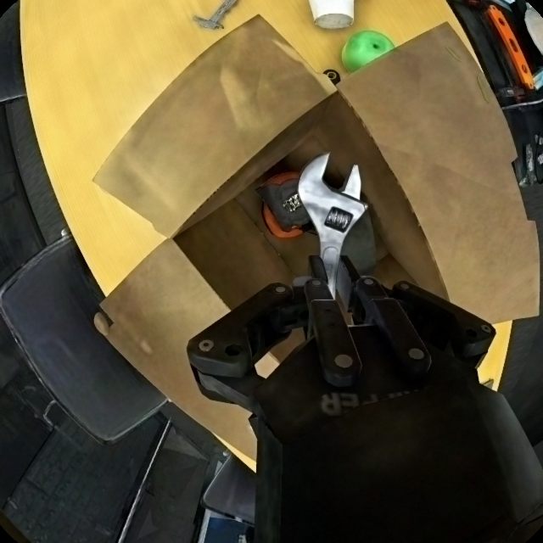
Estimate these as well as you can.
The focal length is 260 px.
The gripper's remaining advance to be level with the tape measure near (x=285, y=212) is 16.7 cm.
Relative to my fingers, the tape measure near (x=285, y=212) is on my left.
